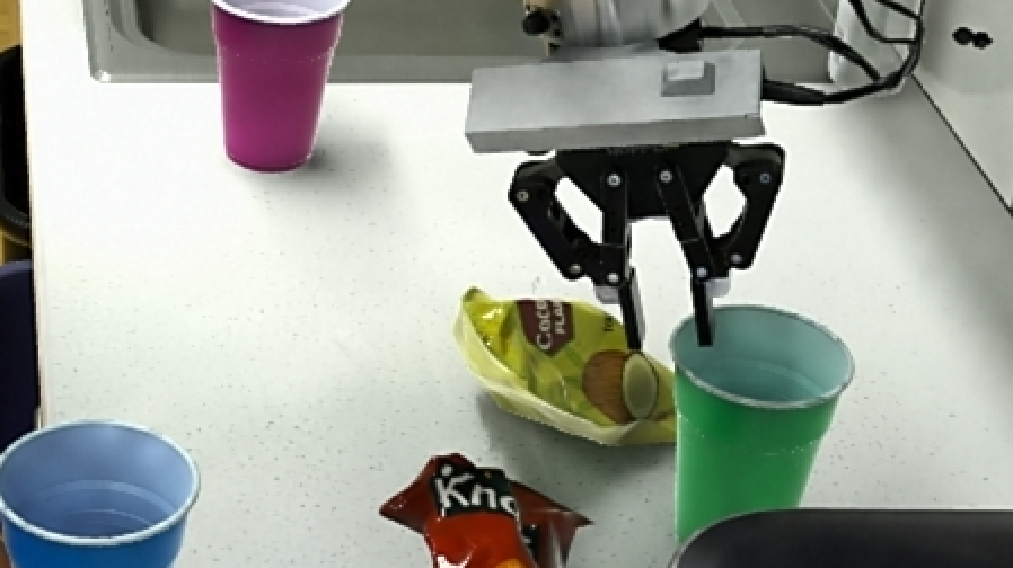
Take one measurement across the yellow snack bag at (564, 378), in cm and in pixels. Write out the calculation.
Actual span ≈ 7.1 cm
Opposite edges: (549, 425), (590, 304)
Apparent span = √((590 − 549)² + (425 − 304)²) = 128 px
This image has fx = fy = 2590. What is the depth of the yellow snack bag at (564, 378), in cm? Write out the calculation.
Distance from the camera = focal length × actual span / apparent span = 2590 × 7.1 / 128 = 143.7 cm
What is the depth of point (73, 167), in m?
1.64
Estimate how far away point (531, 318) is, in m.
1.39
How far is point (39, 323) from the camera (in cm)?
150.4
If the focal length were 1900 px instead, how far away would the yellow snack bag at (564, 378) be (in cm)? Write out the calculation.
Distance from the camera = focal length × actual span / apparent span = 1900 × 7.1 / 128 = 105.4 cm
